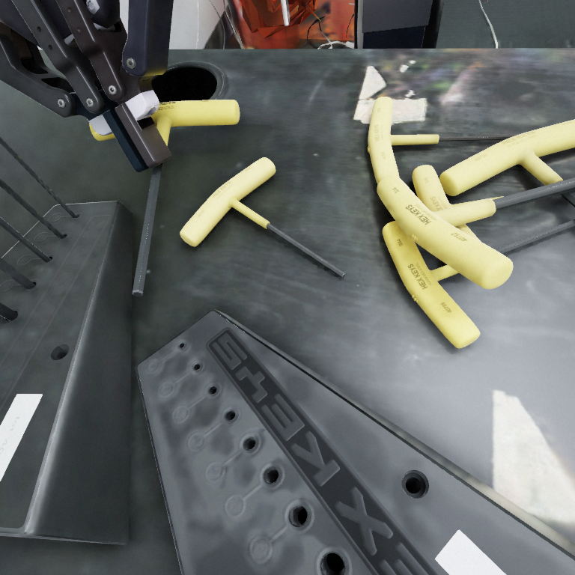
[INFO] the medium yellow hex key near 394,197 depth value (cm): 22.5
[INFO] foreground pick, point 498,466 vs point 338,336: point 498,466
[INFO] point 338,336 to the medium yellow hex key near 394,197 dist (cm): 8.4
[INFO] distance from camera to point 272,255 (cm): 24.5
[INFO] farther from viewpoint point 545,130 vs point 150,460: point 545,130
